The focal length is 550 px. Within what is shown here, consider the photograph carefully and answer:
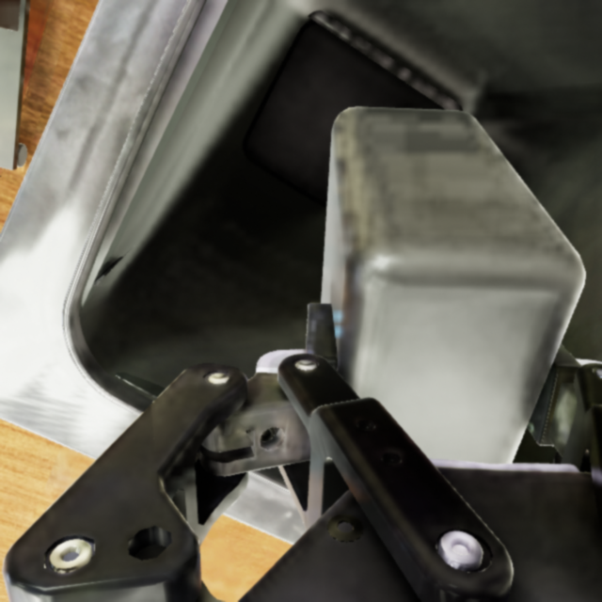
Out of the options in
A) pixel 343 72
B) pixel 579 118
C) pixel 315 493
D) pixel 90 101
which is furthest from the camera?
pixel 343 72

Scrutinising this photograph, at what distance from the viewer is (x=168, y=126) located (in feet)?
0.840

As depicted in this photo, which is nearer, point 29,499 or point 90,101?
point 90,101

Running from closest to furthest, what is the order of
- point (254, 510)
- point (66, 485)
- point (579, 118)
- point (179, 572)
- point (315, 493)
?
point (179, 572) → point (315, 493) → point (254, 510) → point (579, 118) → point (66, 485)

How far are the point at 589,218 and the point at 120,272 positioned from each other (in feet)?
1.605

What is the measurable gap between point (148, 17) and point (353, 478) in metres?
0.221

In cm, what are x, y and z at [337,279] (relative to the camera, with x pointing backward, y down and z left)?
(-13.9, -0.5, -0.9)

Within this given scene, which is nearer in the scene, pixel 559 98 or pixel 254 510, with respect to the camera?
pixel 254 510

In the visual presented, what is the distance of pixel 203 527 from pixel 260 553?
1671mm

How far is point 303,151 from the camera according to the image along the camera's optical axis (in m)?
1.208

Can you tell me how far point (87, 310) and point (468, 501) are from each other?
25.0 cm

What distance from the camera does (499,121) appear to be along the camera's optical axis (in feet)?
3.060

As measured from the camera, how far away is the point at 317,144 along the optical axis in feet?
3.947

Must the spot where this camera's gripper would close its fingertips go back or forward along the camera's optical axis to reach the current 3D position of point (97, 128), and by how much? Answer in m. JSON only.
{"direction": "forward", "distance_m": 0.079}

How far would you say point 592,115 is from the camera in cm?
67.2

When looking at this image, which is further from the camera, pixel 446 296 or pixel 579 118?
pixel 579 118

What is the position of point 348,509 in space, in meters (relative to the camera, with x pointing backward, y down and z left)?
(-0.082, 0.031, -0.007)

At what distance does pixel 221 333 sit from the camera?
40.7cm

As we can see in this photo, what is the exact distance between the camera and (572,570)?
0.236 feet

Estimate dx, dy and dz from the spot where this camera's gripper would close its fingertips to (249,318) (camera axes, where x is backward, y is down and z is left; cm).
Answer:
(-29.5, 0.5, 7.7)

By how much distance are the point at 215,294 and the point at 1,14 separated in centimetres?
83.7

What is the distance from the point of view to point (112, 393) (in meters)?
0.283

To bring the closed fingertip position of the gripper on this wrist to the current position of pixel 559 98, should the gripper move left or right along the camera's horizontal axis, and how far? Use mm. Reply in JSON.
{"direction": "right", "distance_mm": 313}

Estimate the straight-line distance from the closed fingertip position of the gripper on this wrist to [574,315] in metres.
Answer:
0.429

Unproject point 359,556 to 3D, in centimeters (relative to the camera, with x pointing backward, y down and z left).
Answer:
(-7.4, 3.4, -0.8)

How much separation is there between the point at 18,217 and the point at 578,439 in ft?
0.822

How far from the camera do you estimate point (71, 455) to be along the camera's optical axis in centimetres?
147.5
